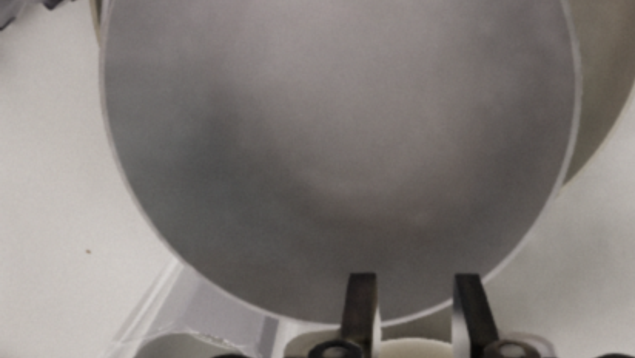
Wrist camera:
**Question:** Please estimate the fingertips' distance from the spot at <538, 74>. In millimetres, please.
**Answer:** 124 millimetres

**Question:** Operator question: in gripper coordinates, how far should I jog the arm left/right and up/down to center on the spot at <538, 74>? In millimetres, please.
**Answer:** 50 millimetres to the right; 47 millimetres up

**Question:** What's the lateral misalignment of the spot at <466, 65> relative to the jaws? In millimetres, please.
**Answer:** 24 millimetres to the right

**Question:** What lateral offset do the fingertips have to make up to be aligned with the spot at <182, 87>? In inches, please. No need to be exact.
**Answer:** 4 inches to the left

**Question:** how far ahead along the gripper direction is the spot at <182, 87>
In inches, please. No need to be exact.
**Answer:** 5 inches

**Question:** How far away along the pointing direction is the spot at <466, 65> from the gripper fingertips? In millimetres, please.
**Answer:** 130 millimetres

